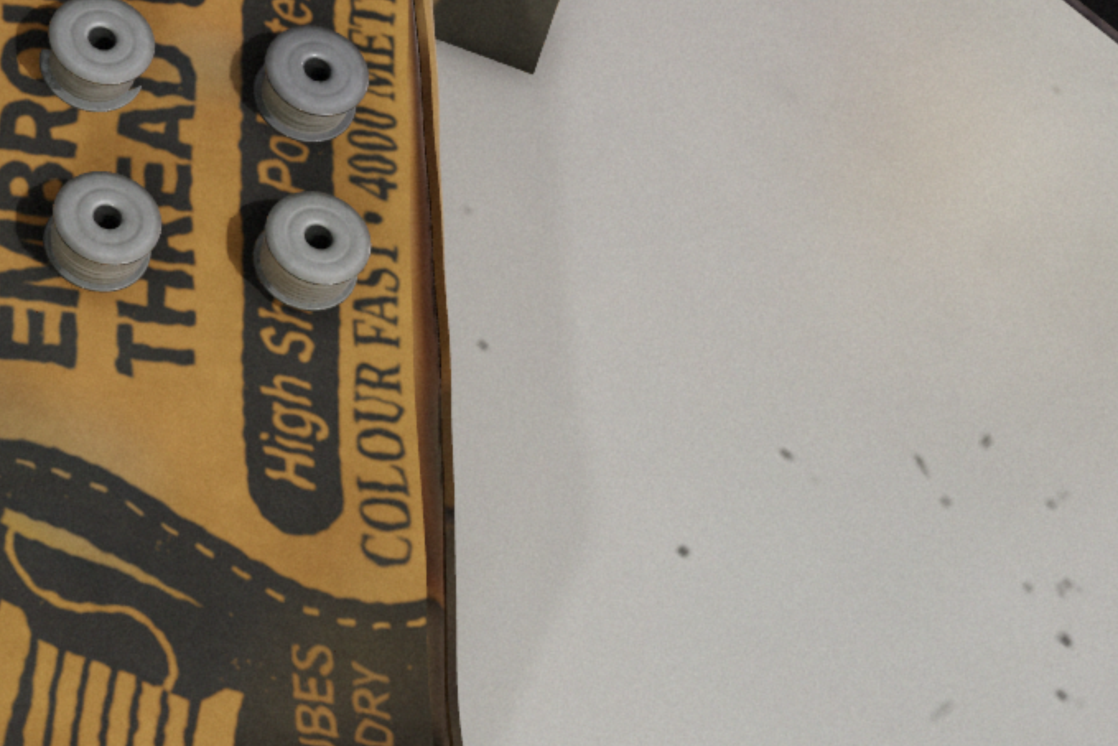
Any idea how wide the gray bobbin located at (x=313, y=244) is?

Roughly 0.8 in.

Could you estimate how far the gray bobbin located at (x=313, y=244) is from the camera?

Roughly 42.4 in.

